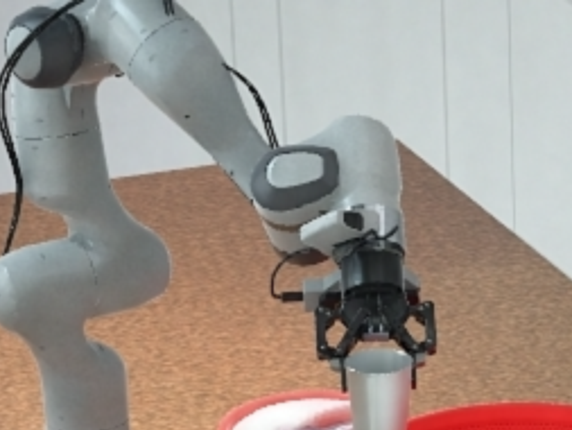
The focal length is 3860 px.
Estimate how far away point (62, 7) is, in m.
4.71
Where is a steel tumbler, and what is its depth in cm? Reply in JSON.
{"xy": [371, 388], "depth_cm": 447.7}
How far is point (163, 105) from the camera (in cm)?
468.9
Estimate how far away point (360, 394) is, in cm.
448.8
